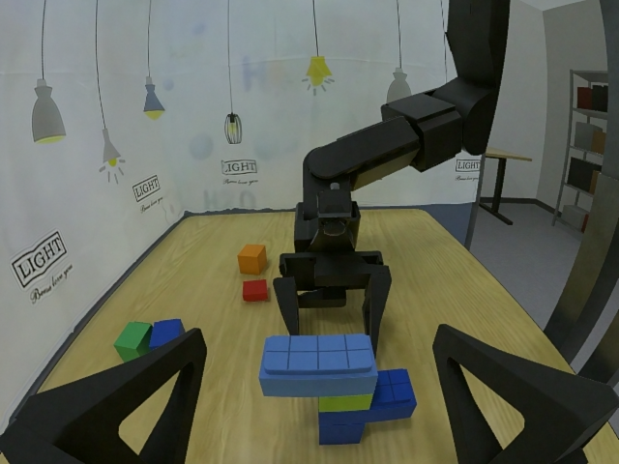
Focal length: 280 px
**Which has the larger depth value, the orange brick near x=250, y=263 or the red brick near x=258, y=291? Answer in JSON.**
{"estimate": "orange brick"}

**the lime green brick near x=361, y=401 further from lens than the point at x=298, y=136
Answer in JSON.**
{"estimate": false}

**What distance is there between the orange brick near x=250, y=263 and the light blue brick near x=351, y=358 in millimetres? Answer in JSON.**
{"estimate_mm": 280}

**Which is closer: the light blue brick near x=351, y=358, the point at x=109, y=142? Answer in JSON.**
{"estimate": "light blue brick near x=351, y=358"}

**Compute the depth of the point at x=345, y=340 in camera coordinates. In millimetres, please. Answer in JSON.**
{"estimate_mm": 150}

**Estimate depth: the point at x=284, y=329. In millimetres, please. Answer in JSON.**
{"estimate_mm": 297}

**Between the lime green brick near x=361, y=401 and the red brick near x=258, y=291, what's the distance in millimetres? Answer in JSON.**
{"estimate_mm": 223}

